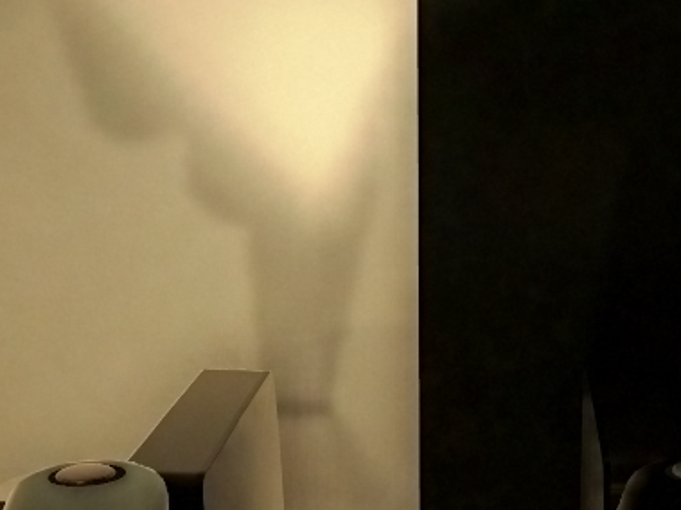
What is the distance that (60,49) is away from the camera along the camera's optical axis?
0.169 meters

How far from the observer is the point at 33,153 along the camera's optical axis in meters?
0.172

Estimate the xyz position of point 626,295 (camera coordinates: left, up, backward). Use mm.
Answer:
(-33, -5, -162)

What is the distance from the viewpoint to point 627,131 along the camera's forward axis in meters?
0.158

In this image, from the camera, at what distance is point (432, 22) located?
159 millimetres

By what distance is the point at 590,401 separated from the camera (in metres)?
0.141

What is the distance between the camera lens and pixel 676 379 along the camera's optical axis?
16.3cm

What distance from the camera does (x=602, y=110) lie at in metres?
0.158

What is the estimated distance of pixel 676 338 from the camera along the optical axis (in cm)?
16.2

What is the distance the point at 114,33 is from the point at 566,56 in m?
0.052

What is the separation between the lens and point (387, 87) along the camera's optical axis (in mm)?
164

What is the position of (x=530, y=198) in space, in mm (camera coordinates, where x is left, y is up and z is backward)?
(-22, 6, -161)

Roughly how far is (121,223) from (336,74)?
31 mm

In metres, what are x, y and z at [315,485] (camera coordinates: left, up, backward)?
(0.003, -0.028, -0.175)
